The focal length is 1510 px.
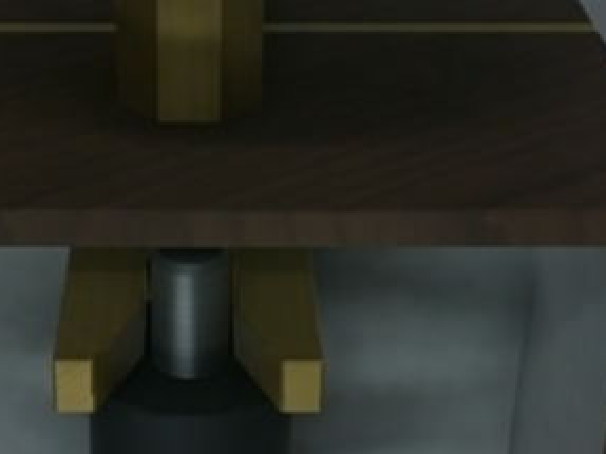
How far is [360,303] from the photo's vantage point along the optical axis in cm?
20.7

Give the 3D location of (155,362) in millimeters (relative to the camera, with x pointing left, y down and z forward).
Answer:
(15, 14, 156)

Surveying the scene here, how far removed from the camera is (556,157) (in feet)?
0.523

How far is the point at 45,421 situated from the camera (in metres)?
0.214

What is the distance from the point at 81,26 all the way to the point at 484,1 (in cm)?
5.3

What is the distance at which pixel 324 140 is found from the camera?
0.161 meters

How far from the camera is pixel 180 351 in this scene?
15.3 cm

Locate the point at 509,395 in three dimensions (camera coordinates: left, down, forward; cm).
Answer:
(-2.9, 2.4, 21.6)

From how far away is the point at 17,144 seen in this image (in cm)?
15.8

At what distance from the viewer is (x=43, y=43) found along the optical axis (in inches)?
7.24

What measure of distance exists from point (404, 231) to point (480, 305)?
6.2 centimetres

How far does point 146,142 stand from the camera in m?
0.160

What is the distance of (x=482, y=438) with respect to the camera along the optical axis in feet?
0.719

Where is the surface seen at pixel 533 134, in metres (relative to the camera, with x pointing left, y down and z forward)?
(-0.025, -0.010, 0.164)
